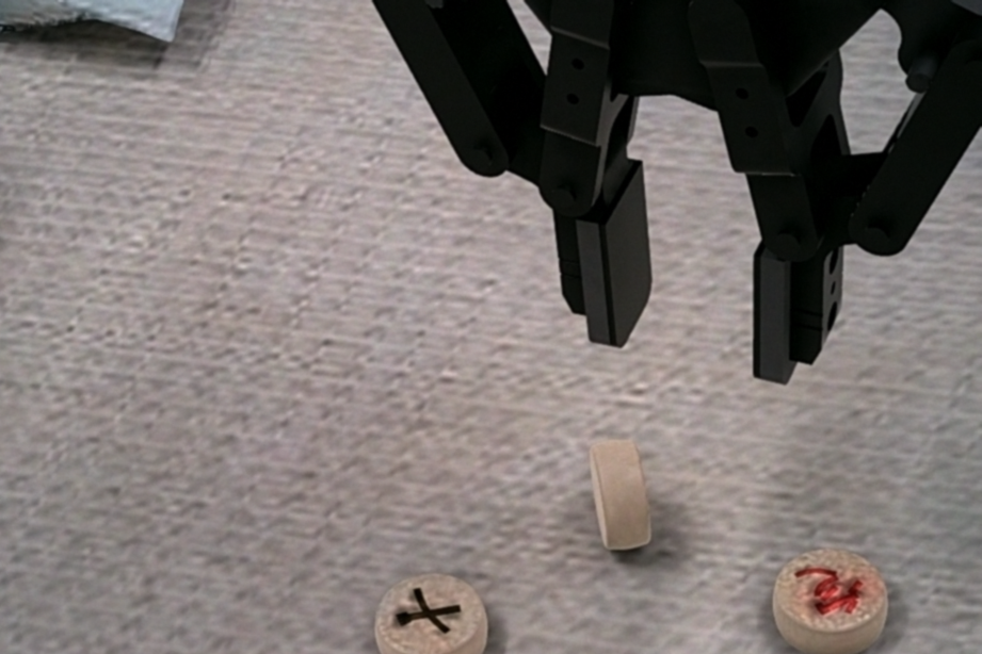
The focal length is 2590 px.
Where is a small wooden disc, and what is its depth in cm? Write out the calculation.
Position in the image: (623, 475)
Endpoints: (612, 440), (628, 548)
Size in pixels = √((628 - 612)² + (548 - 440)²) = 109 px
Real size ≈ 2.5 cm
Distance = focal length · real size / size in pixels = 2590 · 2.5 / 109 = 59.4 cm
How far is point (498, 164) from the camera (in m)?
0.532
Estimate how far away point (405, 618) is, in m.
0.582
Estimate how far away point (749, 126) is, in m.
0.491
